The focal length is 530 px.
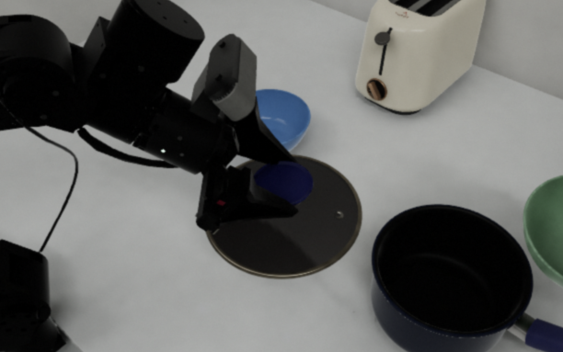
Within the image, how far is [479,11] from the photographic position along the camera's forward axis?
81.2 cm

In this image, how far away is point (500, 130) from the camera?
2.671 feet

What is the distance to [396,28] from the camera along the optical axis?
753 mm

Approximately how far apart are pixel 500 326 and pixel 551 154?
0.37 meters

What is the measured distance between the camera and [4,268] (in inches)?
20.32

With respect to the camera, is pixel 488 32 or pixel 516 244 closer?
pixel 516 244

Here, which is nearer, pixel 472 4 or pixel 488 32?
pixel 472 4

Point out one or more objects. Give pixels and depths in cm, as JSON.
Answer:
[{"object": "dark blue saucepan", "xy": [462, 311], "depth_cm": 60.7}, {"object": "cream toaster", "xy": [390, 67], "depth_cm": 78.5}]

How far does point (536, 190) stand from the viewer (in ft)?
1.67

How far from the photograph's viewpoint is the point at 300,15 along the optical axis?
1.07 metres

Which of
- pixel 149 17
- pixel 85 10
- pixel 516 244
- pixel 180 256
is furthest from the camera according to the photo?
pixel 85 10

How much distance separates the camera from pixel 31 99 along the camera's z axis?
379 mm

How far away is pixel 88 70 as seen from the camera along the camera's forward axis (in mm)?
392

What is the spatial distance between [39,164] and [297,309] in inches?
18.09

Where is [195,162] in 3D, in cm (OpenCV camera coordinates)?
(-7.2, -1.2, 44.6)

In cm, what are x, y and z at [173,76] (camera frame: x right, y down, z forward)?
(-8.3, -7.6, 40.7)

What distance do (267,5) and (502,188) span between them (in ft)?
2.04

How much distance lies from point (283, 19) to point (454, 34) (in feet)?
1.27
